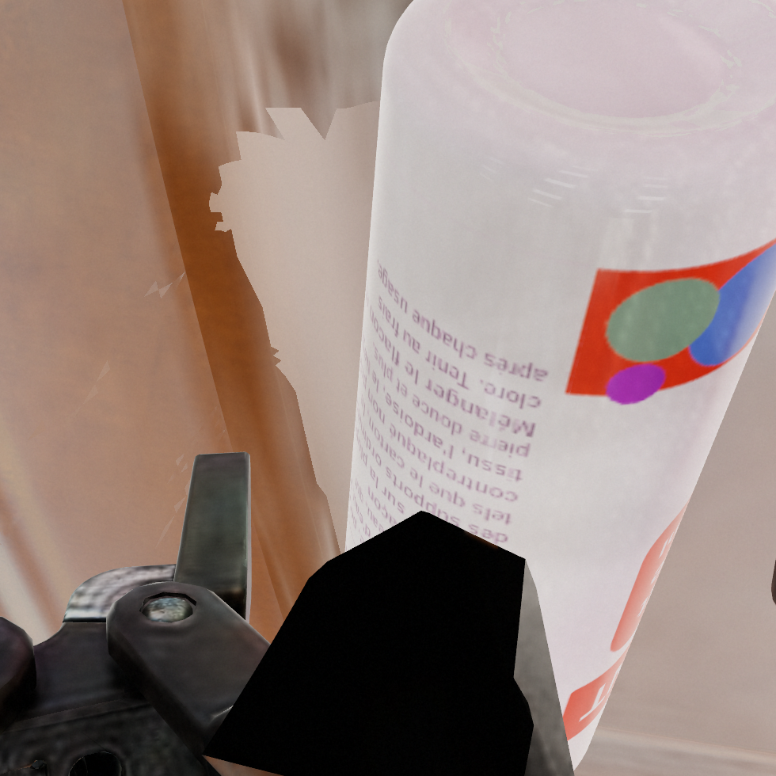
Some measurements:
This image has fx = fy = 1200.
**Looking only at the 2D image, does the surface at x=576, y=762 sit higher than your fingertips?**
No.

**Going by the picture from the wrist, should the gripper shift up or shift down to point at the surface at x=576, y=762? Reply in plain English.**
Down, toward the surface at x=576, y=762.

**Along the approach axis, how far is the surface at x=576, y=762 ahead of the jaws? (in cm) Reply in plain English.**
Approx. 2.5 centimetres.

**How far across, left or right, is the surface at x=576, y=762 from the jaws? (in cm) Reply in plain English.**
Looks like 2.2 centimetres to the right.

